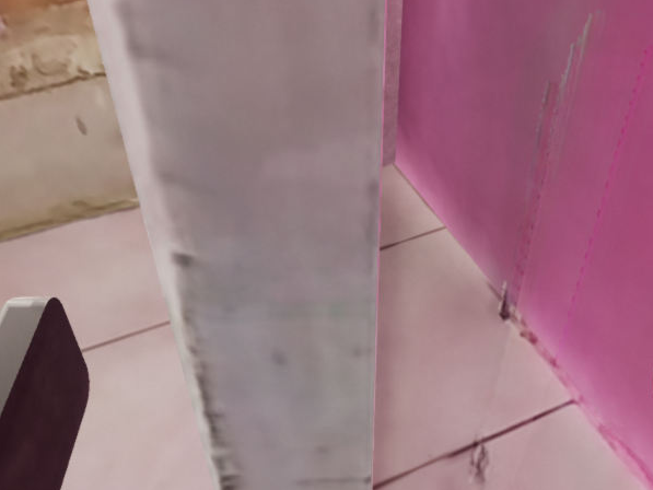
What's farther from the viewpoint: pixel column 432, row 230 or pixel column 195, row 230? pixel column 432, row 230
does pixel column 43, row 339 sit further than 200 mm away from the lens Nope.
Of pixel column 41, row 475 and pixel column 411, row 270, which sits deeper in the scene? pixel column 411, row 270
